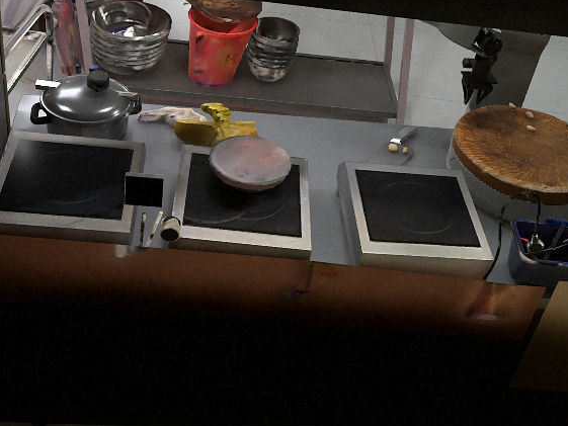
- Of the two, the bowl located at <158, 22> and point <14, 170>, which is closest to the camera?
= point <14, 170>
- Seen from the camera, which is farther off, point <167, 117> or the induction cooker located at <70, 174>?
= point <167, 117>
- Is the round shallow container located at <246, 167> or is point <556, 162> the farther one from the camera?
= point <556, 162>
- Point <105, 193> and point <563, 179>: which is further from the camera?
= point <563, 179>
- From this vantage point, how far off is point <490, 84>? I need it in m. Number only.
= 2.63
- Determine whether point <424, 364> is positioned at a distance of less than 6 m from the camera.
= Yes
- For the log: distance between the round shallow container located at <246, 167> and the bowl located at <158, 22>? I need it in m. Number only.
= 2.16
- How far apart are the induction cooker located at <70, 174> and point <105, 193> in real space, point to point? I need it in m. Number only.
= 0.12
